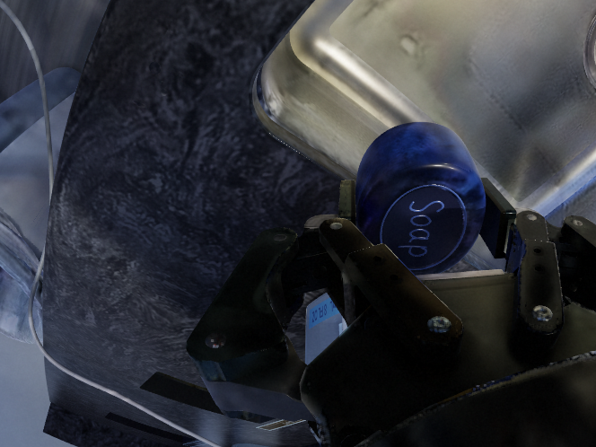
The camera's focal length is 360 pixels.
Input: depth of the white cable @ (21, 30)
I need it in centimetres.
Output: 35.4 centimetres
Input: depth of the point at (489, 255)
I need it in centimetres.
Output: 30.2 centimetres
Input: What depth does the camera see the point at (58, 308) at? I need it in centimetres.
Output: 36.9 centimetres
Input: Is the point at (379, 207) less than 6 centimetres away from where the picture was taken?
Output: no
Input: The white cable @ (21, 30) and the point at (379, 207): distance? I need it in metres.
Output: 0.547 metres
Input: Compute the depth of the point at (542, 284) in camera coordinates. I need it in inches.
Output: 2.9 inches
